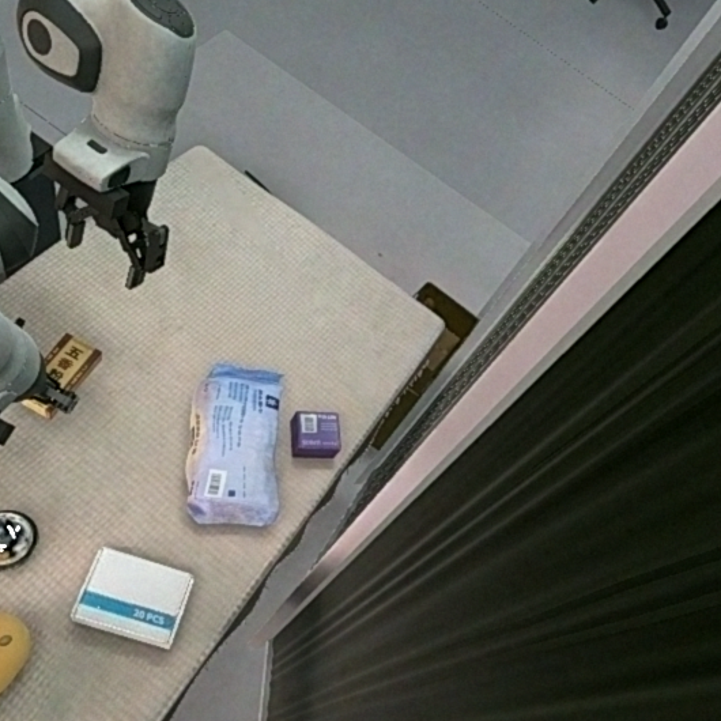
Looking at this photo, what's the depth of the tissue pack at x=244, y=480?
A) 41.5 cm
B) 64.2 cm
C) 99.4 cm
=> C) 99.4 cm
Looking at this photo, what's the depth of the silver service bell at x=7, y=528?
A) 89.2 cm
B) 9.3 cm
C) 19.8 cm
D) 42.0 cm
=> A) 89.2 cm
Looking at this photo, what's the depth of the white box at x=113, y=576?
A) 89.7 cm
B) 62.7 cm
=> A) 89.7 cm
Looking at this photo, what's the depth of the spot at x=159, y=638?
A) 319.3 cm
B) 610.2 cm
C) 87.4 cm
D) 167.1 cm
=> C) 87.4 cm
Looking at this photo, what's the depth of the spot at x=154, y=120?
A) 76.1 cm
B) 18.2 cm
C) 47.2 cm
D) 29.3 cm
=> A) 76.1 cm
